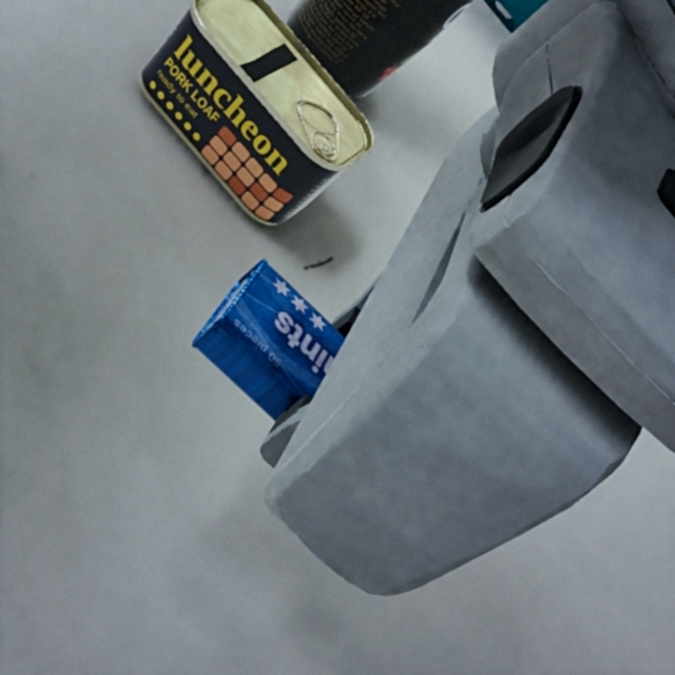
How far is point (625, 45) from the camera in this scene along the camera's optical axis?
0.23 m

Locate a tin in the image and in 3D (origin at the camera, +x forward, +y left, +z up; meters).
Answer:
(256,134), at (0.502, 0.035, 0.088)

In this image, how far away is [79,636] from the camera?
36.2 centimetres

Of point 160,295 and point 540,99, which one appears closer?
point 540,99

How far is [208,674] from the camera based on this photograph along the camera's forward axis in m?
0.39

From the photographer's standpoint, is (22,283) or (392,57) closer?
(22,283)

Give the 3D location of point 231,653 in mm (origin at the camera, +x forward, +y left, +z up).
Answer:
(396, 36, -108)

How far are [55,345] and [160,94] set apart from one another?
15.1 cm

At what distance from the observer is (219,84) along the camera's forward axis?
0.50 m

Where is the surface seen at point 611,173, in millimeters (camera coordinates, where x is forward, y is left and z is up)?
(219, -52, 31)

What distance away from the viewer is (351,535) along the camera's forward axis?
9.71 inches

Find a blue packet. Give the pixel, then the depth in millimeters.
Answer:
[276, 321], 349 millimeters

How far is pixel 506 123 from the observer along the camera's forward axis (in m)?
0.25

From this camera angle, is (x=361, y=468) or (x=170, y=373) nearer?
(x=361, y=468)

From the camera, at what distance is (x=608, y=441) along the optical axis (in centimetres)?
23.2

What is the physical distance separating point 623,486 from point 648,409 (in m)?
0.41

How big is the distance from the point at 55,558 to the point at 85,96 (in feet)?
0.71

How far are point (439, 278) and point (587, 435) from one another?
6.7 cm

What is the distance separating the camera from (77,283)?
439mm
